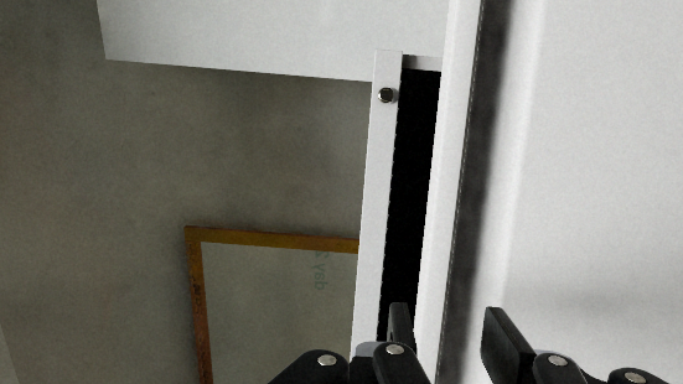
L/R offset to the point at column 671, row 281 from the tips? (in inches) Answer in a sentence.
The off-center distance of the point at column 671, row 281 from the gripper centerline is 4.3 inches right.
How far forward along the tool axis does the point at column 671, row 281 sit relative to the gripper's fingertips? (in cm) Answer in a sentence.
Looking down the gripper's axis, the fingertips are behind the point at column 671, row 281 by 2.9 centimetres.
